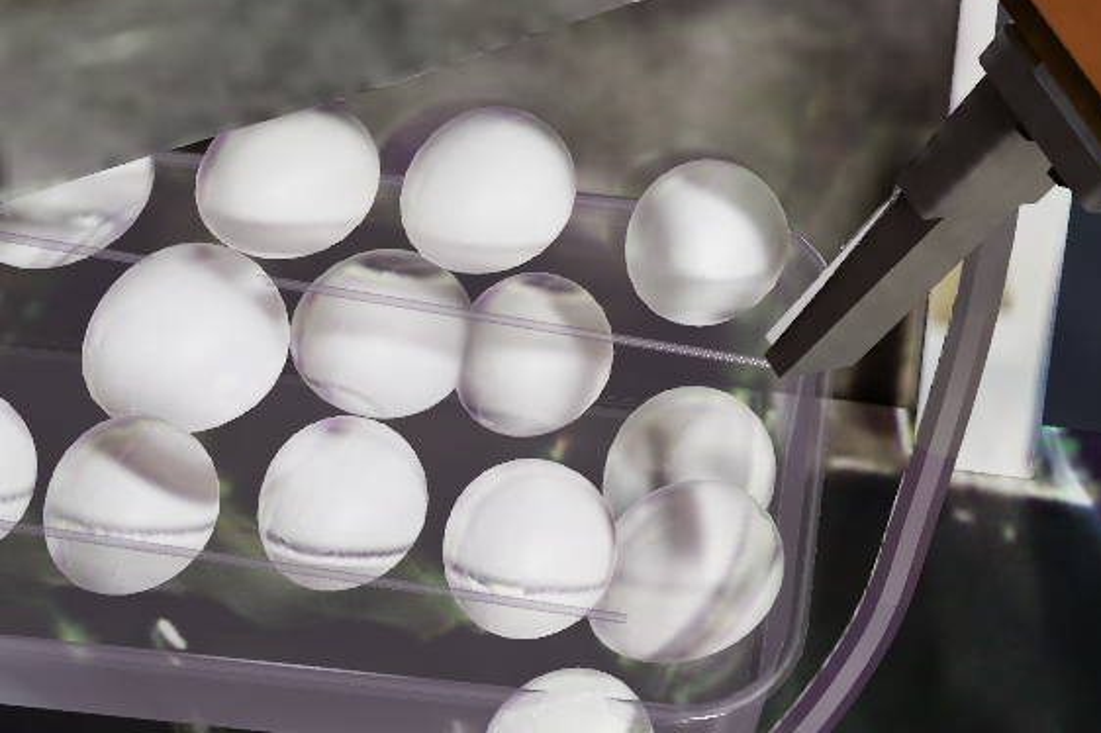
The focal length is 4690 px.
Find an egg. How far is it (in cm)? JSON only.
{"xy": [318, 508], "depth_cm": 112.1}
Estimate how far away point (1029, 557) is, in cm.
121.0
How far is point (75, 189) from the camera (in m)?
1.18
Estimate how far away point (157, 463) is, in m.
1.12
